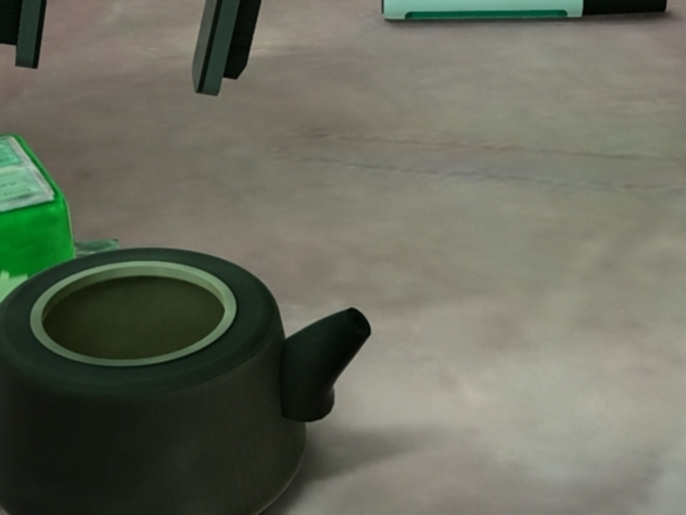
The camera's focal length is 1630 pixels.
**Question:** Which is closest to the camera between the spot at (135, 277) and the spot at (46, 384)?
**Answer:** the spot at (46, 384)

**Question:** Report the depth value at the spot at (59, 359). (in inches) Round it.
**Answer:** 18 inches

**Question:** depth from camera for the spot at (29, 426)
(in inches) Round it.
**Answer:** 18 inches

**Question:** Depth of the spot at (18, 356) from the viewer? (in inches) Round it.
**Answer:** 18 inches

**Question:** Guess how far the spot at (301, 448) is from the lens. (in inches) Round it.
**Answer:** 19 inches

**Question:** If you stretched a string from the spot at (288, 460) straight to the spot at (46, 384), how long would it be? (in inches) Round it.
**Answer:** 3 inches

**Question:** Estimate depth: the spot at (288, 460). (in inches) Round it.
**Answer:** 19 inches

